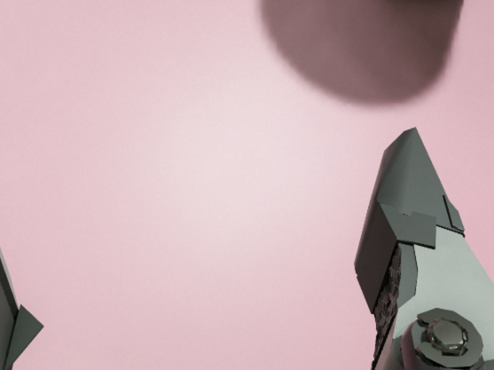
(1) Which is closer, the spot at pixel (376, 122) or the spot at pixel (365, 352), to the gripper fingertips? Answer in a sentence.
Solution: The spot at pixel (365, 352) is nearer.
